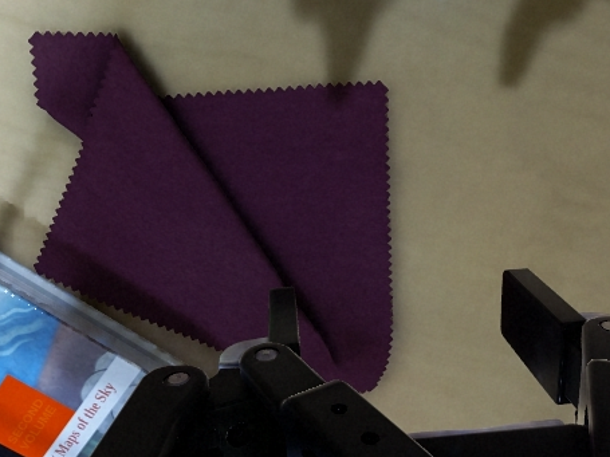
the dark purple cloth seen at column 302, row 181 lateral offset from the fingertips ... left 0.025 meters
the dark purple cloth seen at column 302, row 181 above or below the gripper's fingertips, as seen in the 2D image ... above
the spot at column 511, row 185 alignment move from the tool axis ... right 0.067 meters, then up 0.016 meters
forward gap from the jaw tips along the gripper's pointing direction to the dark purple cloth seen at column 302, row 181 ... 0.082 meters
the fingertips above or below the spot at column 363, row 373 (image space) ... above
